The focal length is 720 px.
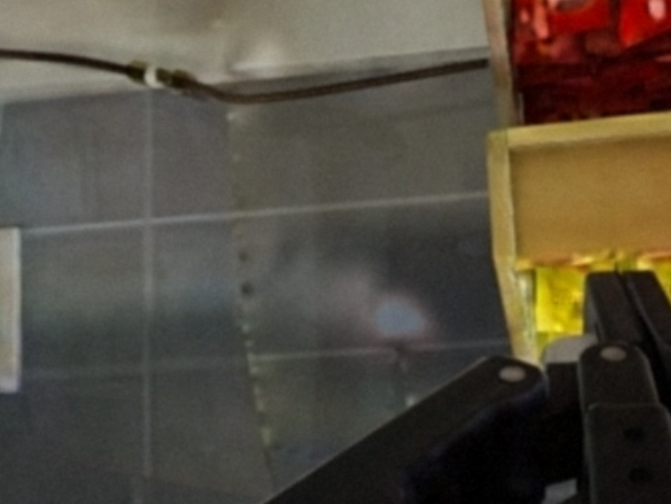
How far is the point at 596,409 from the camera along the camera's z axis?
0.10 m

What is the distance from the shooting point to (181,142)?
1.886 feet

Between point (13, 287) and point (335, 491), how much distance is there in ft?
1.74

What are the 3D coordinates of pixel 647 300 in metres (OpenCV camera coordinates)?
(0.064, 0.010, 0.140)

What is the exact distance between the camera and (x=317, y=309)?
1.690 feet

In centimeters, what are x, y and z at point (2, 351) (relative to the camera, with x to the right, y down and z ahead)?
(-22.9, 7.7, 56.5)

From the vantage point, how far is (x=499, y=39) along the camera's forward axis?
0.33m

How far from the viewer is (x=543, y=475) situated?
0.12m

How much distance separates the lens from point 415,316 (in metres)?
0.49

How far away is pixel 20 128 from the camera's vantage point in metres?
0.61

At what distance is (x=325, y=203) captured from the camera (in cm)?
53.3

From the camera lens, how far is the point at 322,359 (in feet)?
1.66

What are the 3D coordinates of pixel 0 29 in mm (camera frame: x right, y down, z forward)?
(-231, -151, 617)
